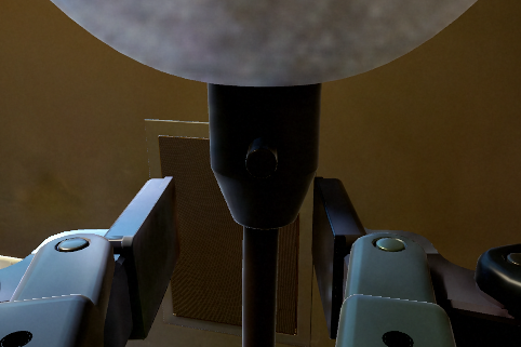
Q1. After going 0.06 m forward, am I still short of the spot at pixel (259, 67)? Answer yes or no.
A1. No

Q2. How far forward must the end effector still travel before its fingertips draw level with the spot at pixel (259, 227)?
A2. 0.064 m

Q3. Does the spot at pixel (399, 38) sit on the left-hand side of the gripper in this picture? Answer yes or no.
A3. No

